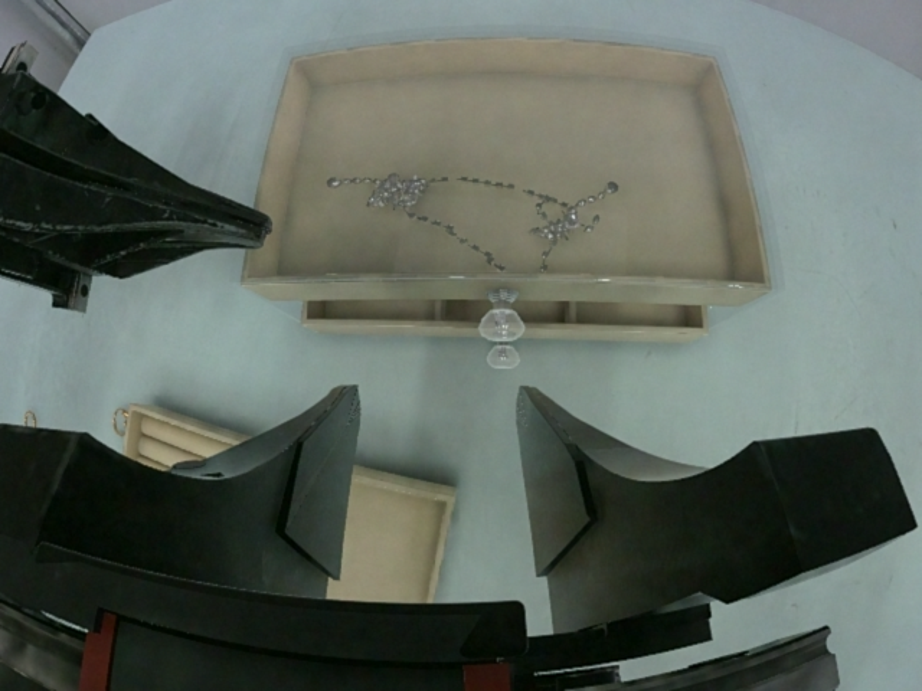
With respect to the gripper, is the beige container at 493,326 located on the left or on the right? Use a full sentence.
With respect to the fingers, the beige container at 493,326 is located on the right.
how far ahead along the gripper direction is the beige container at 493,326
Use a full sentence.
Along the tool axis, the beige container at 493,326 sits beyond the tool tip by 3.5 cm.
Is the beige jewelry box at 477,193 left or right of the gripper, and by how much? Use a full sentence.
Taken left-right from the claw, the beige jewelry box at 477,193 is located 1.6 cm to the right.
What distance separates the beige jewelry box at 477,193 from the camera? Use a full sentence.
Judging by eye, the beige jewelry box at 477,193 is 17.3 cm from the camera.
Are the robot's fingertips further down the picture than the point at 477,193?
Yes.
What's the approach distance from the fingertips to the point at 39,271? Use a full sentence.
The gripper's remaining advance to be level with the point at 39,271 is 3.2 cm.
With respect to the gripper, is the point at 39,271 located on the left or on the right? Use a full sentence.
Measured against the claw, the point at 39,271 lies left.
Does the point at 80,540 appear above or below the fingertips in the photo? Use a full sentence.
The point at 80,540 appears below the fingertips in the photo.
